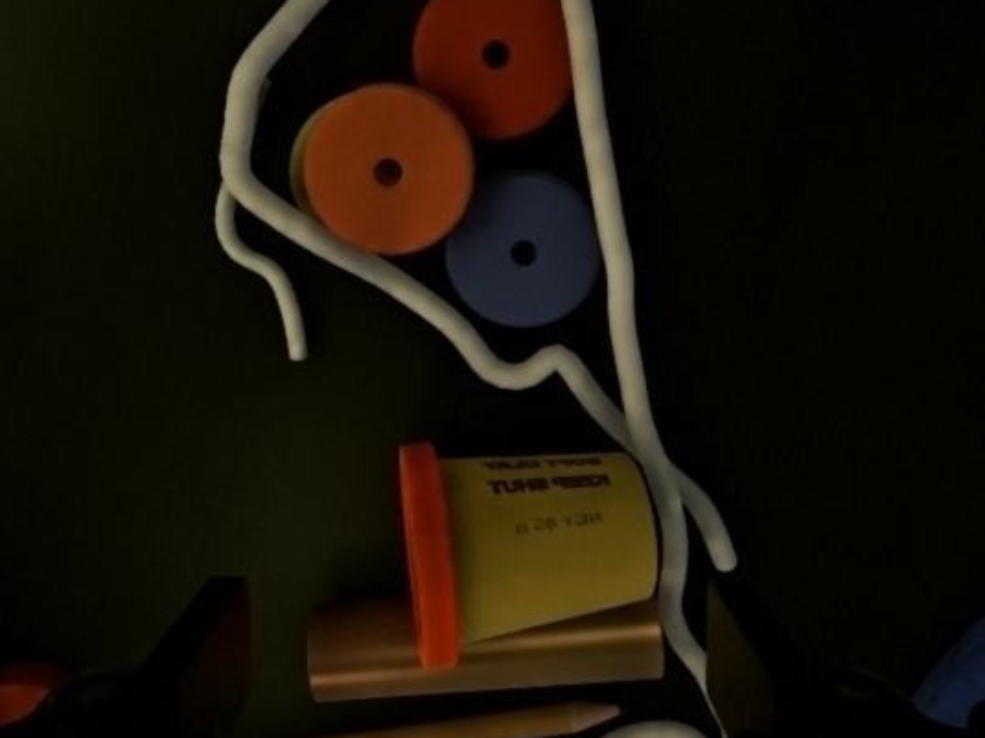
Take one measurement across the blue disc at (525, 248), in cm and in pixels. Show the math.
Actual span ≈ 3.7 cm
Edges: (487, 318), (564, 180)
Apparent span = √((564 − 487)² + (318 − 180)²) = 158 px
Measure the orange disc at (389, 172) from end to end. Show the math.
Actual span ≈ 3.7 cm
Edges: (389, 83), (389, 255)
Apparent span = 255 − 83 = 172 px
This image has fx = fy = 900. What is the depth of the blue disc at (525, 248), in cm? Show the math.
Distance from the camera = focal length × actual span ÷ apparent span = 900 × 3.7 ÷ 158 = 21.1 cm
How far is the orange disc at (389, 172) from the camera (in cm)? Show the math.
Distance from the camera = focal length × actual span ÷ apparent span = 900 × 3.7 ÷ 172 = 19.4 cm
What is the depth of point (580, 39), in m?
0.19
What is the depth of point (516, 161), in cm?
21.6
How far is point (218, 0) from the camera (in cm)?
20.5
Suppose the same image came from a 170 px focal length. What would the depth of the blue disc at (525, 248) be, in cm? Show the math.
Distance from the camera = focal length × actual span ÷ apparent span = 170 × 3.7 ÷ 158 = 4.0 cm
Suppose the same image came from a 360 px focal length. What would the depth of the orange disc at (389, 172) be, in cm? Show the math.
Distance from the camera = focal length × actual span ÷ apparent span = 360 × 3.7 ÷ 172 = 7.7 cm
